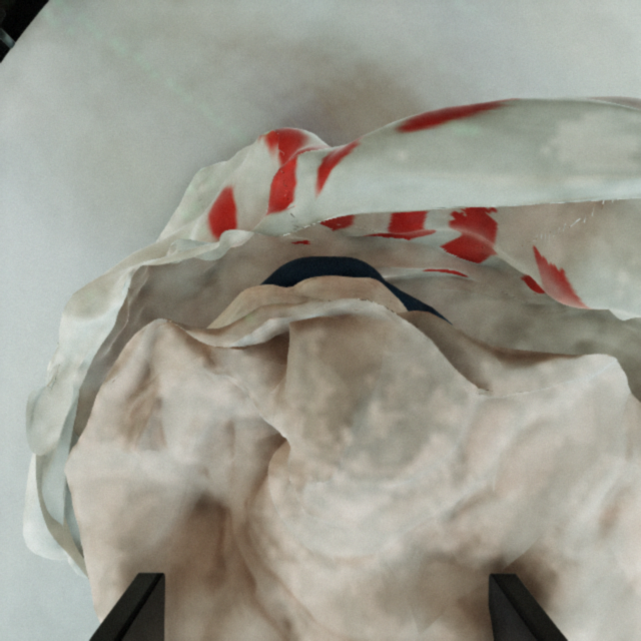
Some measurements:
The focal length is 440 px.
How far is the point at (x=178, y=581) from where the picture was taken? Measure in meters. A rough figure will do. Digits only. 0.13
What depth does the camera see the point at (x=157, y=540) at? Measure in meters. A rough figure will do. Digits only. 0.13
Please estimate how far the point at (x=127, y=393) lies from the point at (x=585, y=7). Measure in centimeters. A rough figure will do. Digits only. 33
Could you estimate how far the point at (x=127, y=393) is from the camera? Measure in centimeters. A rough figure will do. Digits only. 13
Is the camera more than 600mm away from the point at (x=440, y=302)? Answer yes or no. No
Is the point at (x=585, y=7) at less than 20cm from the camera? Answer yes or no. No
